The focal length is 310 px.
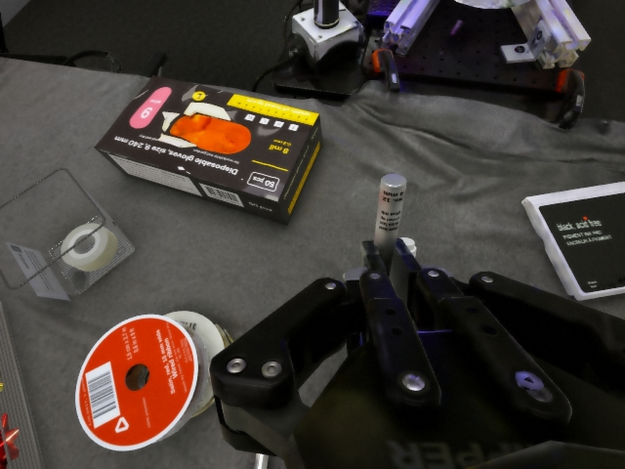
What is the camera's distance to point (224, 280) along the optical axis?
355 mm

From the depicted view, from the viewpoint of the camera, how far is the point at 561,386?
7.5 centimetres

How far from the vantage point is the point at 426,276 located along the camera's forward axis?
0.122 metres

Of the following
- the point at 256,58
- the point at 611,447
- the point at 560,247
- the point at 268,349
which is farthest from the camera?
the point at 256,58

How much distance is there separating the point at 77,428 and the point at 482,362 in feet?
1.254

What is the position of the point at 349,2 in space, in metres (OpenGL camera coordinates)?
(0.063, 0.399, -0.536)

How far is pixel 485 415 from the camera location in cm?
6.9

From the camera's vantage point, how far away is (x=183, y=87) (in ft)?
1.327

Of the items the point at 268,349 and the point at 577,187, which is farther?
the point at 577,187

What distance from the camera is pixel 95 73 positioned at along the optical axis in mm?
517

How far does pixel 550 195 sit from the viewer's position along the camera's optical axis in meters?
0.361

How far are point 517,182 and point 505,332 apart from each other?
37.4 cm

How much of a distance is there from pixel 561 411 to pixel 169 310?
34.9cm

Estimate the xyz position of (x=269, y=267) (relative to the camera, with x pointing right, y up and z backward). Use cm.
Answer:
(-5.0, -3.8, -35.9)

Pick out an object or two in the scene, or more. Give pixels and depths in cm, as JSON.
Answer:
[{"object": "black glove box", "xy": [219, 153], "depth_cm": 35.7}, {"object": "clear case", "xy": [22, 226], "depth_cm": 34.4}, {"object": "silver marker", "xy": [387, 238], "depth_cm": 15.1}, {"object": "red ribbon spool", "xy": [109, 421], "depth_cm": 24.1}]

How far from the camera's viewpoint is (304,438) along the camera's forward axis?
0.067m

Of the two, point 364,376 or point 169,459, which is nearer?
point 364,376

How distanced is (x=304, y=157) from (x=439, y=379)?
1.045 ft
